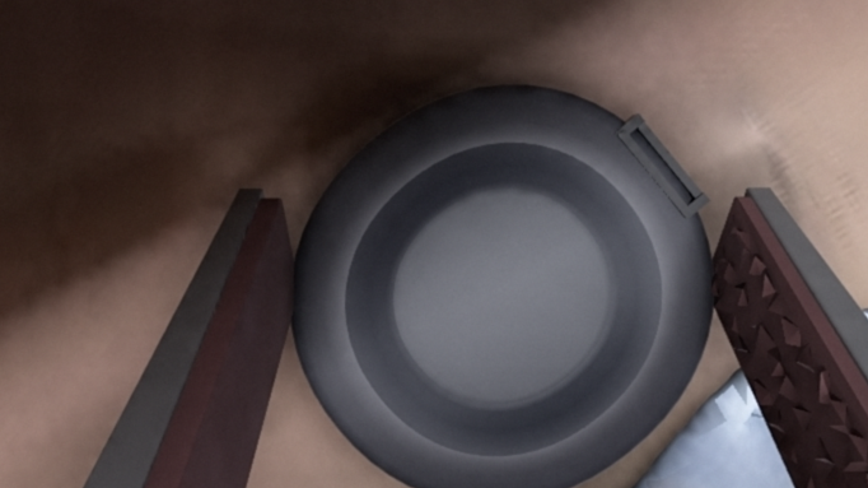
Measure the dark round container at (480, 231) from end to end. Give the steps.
Actual size ≈ 6.8 cm
Opposite edges: (338, 429), (671, 155)
Apparent size = √((671 − 338)² + (429 − 155)²) = 431 px
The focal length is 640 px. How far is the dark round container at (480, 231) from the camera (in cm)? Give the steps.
Depth = focal length × actual size / apparent size = 640 × 6.8 / 431 = 10.1 cm
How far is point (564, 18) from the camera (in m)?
0.120
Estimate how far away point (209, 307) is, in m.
0.076
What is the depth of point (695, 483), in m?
0.114
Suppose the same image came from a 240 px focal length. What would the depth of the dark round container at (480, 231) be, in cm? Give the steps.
Depth = focal length × actual size / apparent size = 240 × 6.8 / 431 = 3.8 cm
